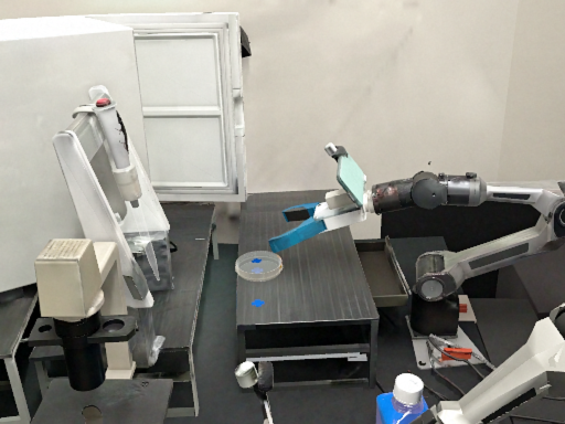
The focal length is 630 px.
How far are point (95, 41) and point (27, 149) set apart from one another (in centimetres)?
21.9

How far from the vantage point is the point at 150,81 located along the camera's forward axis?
139.3cm

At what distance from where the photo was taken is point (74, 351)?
0.758 meters

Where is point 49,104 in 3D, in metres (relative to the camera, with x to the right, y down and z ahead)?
(-0.396, -0.183, 1.062)

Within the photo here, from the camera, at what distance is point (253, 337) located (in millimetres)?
1308

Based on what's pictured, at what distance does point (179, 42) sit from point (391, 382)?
829mm

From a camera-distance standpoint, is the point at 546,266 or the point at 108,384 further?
the point at 546,266

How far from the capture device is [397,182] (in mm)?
1178

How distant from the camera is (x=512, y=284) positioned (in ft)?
5.299

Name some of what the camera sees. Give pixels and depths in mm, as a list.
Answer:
- white pipette (126, 182): 995 mm
- beige microscope (80, 272): 704 mm

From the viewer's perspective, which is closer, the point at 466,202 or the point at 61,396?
the point at 61,396

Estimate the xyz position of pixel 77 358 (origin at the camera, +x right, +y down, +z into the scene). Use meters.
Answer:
(-0.250, 0.178, 0.763)

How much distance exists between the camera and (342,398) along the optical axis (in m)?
1.133

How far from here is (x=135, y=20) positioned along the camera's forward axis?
4.416ft

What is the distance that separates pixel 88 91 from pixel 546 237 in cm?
85.7

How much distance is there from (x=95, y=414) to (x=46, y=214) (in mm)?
382

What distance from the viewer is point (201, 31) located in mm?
1340

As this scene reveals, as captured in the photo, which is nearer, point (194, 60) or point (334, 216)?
point (334, 216)
